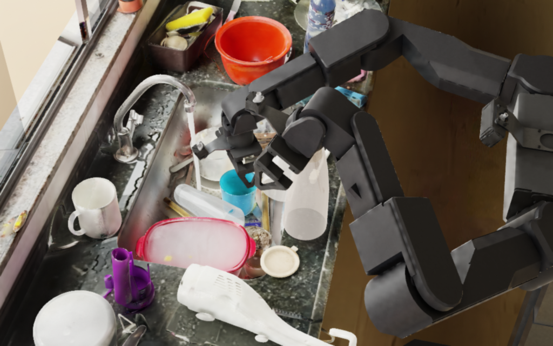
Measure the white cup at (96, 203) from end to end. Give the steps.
True span ≈ 12.3 cm
Edge pixels: (92, 237), (101, 177)
Span in the image = sqrt((101 - 92)^2 + (237 - 177)^2) = 61 px
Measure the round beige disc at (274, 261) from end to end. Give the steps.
True span ≈ 7.7 cm
Edge pixels: (260, 261), (299, 261)
Span in the image = 299 - 260 = 39 px
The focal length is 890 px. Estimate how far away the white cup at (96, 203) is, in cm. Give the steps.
Depth = focal length * true span / span in the image = 890 * 12.3 / 61 = 179.5 cm
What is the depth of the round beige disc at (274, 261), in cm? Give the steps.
Depth = focal length * true span / span in the image = 890 * 7.7 / 39 = 175.7 cm
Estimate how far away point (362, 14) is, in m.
1.819
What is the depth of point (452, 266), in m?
1.232
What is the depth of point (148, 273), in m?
1.677
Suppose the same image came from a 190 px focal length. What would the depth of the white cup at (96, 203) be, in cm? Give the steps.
Depth = focal length * true span / span in the image = 190 * 12.3 / 61 = 38.3 cm
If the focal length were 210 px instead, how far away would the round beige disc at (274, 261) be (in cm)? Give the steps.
Depth = focal length * true span / span in the image = 210 * 7.7 / 39 = 41.5 cm
